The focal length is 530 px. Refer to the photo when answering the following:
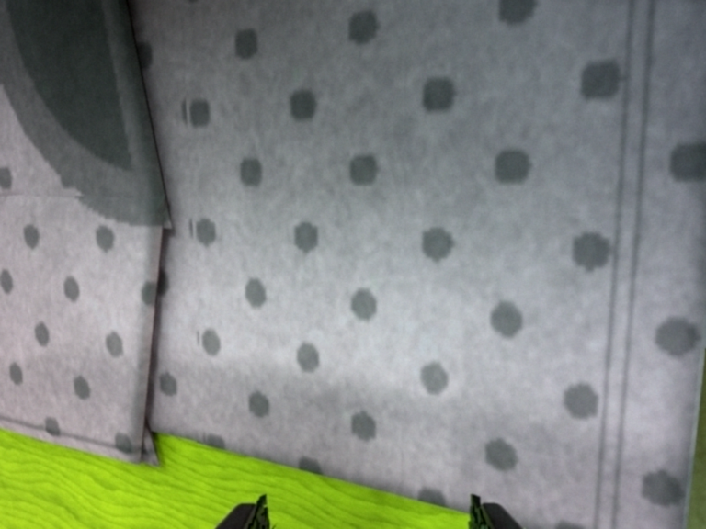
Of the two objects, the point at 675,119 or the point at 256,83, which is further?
the point at 256,83

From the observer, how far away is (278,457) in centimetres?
16.7

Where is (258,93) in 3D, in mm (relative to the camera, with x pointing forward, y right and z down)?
(150, -27, -49)

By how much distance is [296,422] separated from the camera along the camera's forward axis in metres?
0.162

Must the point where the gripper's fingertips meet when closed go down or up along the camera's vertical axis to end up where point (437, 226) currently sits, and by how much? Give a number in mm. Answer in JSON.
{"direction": "up", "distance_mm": 53}

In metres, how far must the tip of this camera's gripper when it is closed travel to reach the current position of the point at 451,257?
0.065

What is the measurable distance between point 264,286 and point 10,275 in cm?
10.7

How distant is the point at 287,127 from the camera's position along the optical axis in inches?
5.83

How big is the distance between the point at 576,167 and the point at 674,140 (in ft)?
0.063

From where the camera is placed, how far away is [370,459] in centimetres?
15.3

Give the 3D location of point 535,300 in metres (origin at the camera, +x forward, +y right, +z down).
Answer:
(0.127, 0.044, 0.009)

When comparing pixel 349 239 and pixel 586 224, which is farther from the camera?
pixel 349 239

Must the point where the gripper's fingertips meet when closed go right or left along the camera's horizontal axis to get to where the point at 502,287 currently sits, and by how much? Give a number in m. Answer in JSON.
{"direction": "right", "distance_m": 0.034}

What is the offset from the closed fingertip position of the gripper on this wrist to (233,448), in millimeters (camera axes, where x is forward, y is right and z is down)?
(82, -42, 18)

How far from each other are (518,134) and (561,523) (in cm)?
9.7

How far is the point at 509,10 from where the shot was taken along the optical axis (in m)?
0.120

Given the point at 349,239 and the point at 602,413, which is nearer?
the point at 602,413

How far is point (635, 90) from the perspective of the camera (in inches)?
4.40

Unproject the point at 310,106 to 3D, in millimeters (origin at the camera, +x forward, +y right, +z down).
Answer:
(144, -12, -43)

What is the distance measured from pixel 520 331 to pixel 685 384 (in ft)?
0.118

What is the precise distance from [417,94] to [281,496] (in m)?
0.133

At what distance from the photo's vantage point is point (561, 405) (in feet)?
0.420

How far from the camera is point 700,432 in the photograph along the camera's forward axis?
0.633ft

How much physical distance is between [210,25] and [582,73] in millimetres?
103

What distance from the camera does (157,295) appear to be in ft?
0.585
